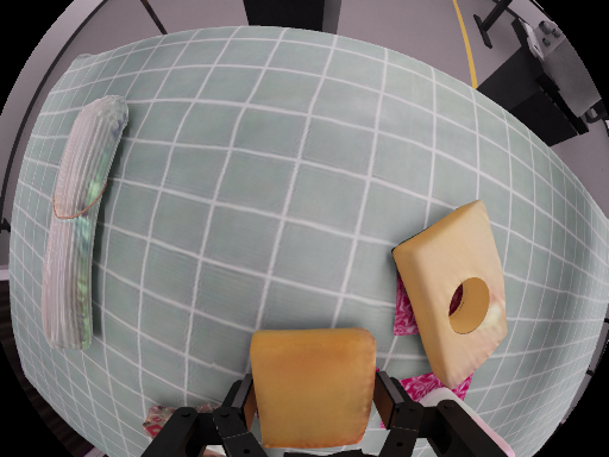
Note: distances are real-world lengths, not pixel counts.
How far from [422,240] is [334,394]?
0.325 feet

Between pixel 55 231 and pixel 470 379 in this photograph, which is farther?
pixel 470 379

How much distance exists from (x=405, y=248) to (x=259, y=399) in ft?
0.394

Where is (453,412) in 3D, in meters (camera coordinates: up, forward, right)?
(-0.087, 0.063, 0.070)

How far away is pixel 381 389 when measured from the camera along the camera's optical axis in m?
0.101

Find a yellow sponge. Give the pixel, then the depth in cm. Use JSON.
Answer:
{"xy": [299, 375], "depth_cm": 10.1}

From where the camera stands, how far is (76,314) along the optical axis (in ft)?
0.330

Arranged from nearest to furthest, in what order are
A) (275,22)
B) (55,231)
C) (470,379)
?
(55,231) → (470,379) → (275,22)

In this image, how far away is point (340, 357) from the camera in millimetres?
104

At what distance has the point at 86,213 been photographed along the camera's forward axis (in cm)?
11.1

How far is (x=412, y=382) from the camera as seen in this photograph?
12.9cm

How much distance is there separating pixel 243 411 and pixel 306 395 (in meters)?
0.036

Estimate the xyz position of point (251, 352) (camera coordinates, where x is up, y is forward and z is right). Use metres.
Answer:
(-0.064, 0.101, -0.027)

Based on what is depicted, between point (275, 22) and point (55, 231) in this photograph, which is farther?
point (275, 22)

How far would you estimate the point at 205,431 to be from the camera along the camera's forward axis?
2.58 inches

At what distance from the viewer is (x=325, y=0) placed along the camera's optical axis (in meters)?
0.206

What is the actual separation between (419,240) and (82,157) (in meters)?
0.236

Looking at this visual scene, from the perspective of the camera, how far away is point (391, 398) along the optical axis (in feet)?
0.286
